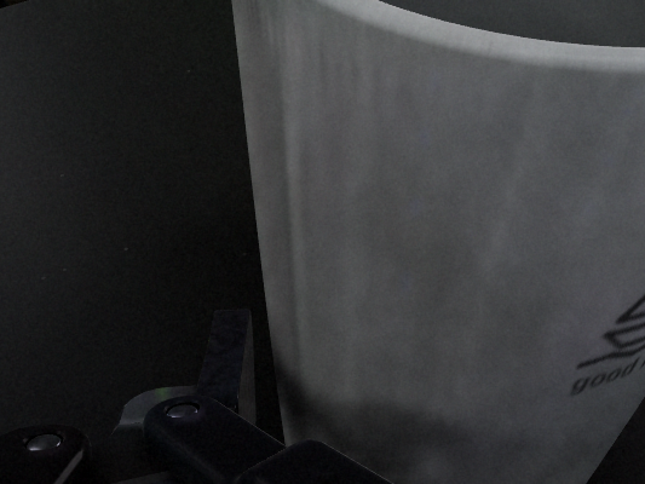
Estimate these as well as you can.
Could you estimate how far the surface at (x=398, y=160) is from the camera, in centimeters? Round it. About 9 cm.
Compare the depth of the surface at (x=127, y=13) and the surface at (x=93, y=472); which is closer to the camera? The surface at (x=93, y=472).
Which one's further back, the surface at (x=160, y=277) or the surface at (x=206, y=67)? The surface at (x=206, y=67).
